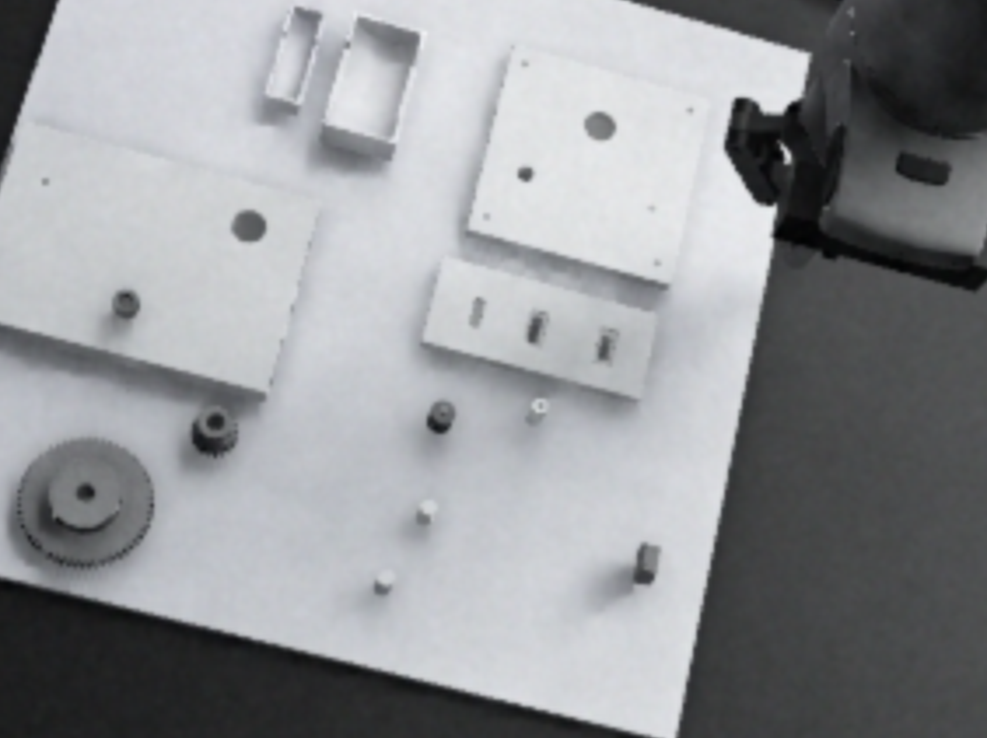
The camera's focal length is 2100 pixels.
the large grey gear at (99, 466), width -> 62 mm.
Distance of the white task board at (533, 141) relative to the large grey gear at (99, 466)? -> 278 mm.
